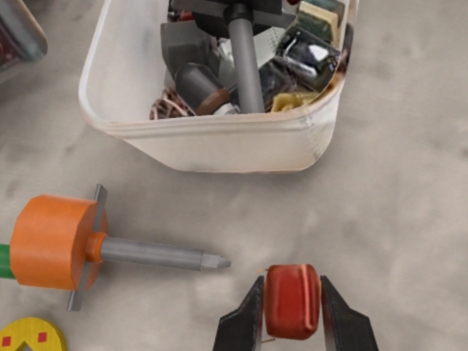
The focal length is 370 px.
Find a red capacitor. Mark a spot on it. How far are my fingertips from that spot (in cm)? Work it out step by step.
Where the fingertips would meet: at (292, 279), depth ~ 15.0 cm
Red capacitor: at (290, 293), depth ~ 14.2 cm
Ahead = object depth - fingertip depth = 14.2 - 15.0 = -0.8 cm
Right of the fingertips ~ -0.1 cm
Down from the fingertips ~ 0.4 cm
Total distance = sqrt(ahead**2 + right**2 + down**2) = sqrt((-0.8)**2 + (-0.1)**2 + 0.4**2) = 0.9 cm
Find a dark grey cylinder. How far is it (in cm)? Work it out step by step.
Pixel: (194, 90)
Edge pixels: (187, 106), (218, 80)
Span in the image = sqrt((218 - 187)**2 + (106 - 80)**2) = 40 px
True span ~ 2.0 cm
Depth = focal length * true span / span in the image = 370 * 2.0 / 40 = 18.5 cm
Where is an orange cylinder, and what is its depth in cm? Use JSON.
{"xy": [72, 259], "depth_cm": 16.9}
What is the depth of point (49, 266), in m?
0.17
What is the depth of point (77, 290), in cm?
17.9
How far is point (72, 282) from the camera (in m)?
0.17
